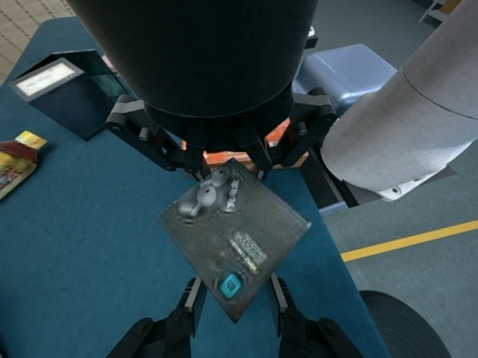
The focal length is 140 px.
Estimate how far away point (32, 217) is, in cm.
24.9
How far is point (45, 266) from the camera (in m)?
0.219
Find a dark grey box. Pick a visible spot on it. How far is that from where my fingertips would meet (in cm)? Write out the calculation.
Where the fingertips would meet: at (236, 281), depth ~ 12.8 cm
Dark grey box: at (257, 221), depth ~ 12.9 cm
Ahead = object depth - fingertip depth = 12.9 - 12.8 = 0.1 cm
Right of the fingertips ~ 2.0 cm
Down from the fingertips ~ -5.6 cm
Total distance = sqrt(ahead**2 + right**2 + down**2) = sqrt(0.1**2 + 2.0**2 + (-5.6)**2) = 5.9 cm
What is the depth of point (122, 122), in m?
0.081
